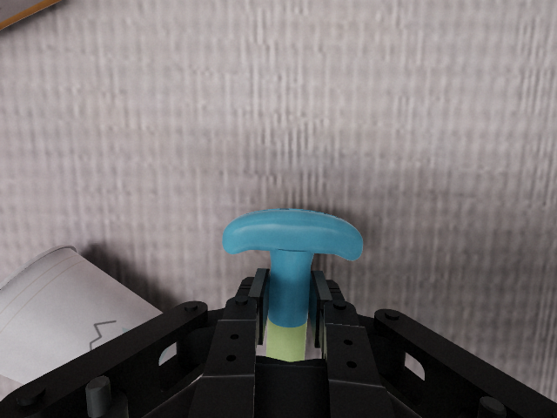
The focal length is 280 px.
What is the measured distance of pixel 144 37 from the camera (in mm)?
161

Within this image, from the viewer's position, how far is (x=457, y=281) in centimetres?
17.8

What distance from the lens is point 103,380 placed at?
0.069 m

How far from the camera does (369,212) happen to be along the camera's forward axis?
0.173 meters

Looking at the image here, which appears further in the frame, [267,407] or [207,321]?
[207,321]

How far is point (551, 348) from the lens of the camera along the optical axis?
0.602 ft

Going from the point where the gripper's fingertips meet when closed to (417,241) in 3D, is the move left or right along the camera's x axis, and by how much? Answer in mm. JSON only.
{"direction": "right", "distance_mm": 81}

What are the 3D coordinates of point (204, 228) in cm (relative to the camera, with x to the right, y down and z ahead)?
(-4.7, 1.2, 17.7)

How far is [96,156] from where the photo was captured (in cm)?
17.1

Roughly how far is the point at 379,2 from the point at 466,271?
169 millimetres

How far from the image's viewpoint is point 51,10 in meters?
0.160

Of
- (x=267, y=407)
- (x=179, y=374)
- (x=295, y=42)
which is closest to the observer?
(x=267, y=407)

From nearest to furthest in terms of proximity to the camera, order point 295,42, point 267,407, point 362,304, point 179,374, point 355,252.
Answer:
point 267,407, point 179,374, point 355,252, point 295,42, point 362,304

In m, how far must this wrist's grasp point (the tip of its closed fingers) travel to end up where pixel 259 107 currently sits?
0.107

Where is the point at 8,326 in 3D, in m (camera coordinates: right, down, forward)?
(-0.119, 0.051, 0.122)

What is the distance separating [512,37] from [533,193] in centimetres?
9.1

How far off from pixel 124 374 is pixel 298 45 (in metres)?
0.171

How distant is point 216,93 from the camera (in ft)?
0.540

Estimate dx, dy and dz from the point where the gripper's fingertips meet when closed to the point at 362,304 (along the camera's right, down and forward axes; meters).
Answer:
(0.049, 0.018, 0.034)

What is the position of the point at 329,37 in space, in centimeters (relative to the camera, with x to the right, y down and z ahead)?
(2.9, -9.8, 15.9)

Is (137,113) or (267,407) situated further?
(137,113)

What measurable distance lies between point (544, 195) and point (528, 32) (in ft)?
0.309

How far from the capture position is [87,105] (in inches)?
6.58

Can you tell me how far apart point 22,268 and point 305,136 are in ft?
0.517

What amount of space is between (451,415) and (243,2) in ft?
0.665

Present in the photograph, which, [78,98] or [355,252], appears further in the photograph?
[78,98]

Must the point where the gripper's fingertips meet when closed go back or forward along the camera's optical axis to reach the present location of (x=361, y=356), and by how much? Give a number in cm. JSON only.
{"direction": "back", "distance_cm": 7.5}
